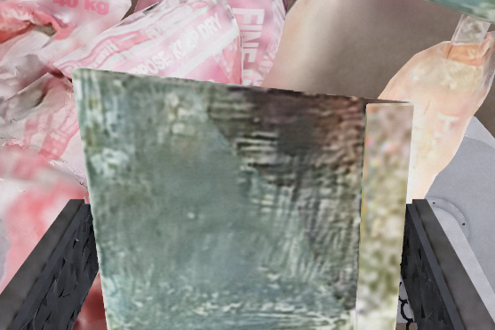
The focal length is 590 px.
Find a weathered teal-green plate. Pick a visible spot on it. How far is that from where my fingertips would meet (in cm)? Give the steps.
Where the fingertips would meet: at (249, 236), depth ≈ 16.7 cm
Weathered teal-green plate: at (228, 264), depth ≈ 16.8 cm
Forward = object depth - fingertip depth = 16.8 - 16.7 = 0.1 cm
Right of the fingertips ≈ -0.6 cm
Down from the fingertips ≈ 0.8 cm
Total distance = √(forward² + right² + down²) = √(0.1² + (-0.6)² + 0.8²) = 1.0 cm
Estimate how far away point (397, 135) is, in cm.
15.1
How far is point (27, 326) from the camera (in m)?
0.12
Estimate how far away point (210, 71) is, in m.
1.07
